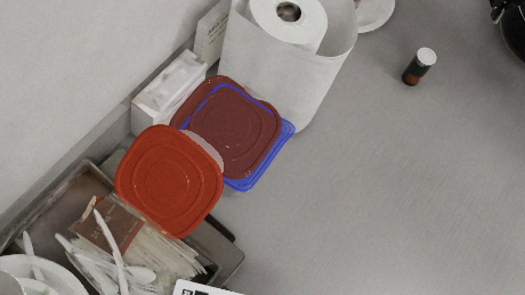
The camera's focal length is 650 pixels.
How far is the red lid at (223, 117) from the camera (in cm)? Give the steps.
Physical span ≈ 17.2 cm
Edges: (194, 90), (264, 157)
Apparent span = √((264 − 194)² + (157 − 90)²) = 97 px
Depth = focal length × physical span / apparent span = 650 × 17.2 / 97 = 115.3 cm
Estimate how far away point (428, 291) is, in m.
1.137
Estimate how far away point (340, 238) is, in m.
1.152
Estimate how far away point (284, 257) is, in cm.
111.4
